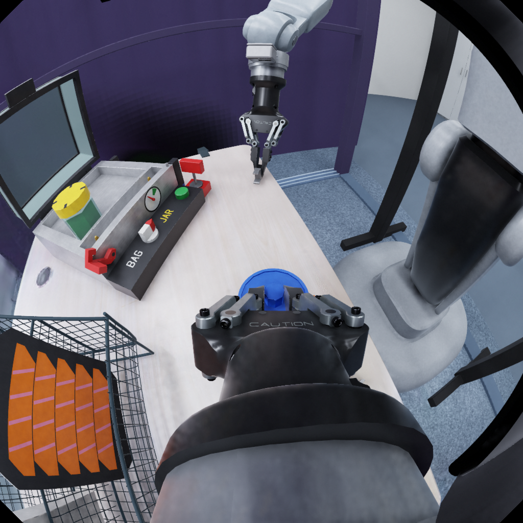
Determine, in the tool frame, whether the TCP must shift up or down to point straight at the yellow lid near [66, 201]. To aim directly at the yellow lid near [66, 201], the end effector must shift, in its own frame, up.
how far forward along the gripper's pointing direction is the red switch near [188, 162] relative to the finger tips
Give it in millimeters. Ignoring sideways offset, the red switch near [188, 162] is ahead of the fingertips along the approach axis by 180 mm.
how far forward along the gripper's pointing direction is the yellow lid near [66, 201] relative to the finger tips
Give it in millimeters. Ignoring sideways offset, the yellow lid near [66, 201] is ahead of the fingertips along the approach axis by 38 mm.
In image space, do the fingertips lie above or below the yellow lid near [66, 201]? The fingertips appear below the yellow lid near [66, 201] in the picture.
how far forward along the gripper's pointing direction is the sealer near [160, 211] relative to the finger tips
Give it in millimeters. Ignoring sideways offset, the sealer near [160, 211] is ahead of the fingertips along the approach axis by 156 mm.
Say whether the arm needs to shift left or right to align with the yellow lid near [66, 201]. Horizontally, the yellow lid near [66, 201] is offset from the gripper to the left.
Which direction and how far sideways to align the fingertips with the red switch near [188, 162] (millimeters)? Taken left-right from the claw, the red switch near [188, 162] is located 142 mm left.
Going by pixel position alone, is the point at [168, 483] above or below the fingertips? In the shot, the point at [168, 483] is below the fingertips.
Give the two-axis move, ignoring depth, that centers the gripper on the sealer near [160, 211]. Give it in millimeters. Centering the claw on the sealer near [160, 211] means moving it 184 mm left and 85 mm up.
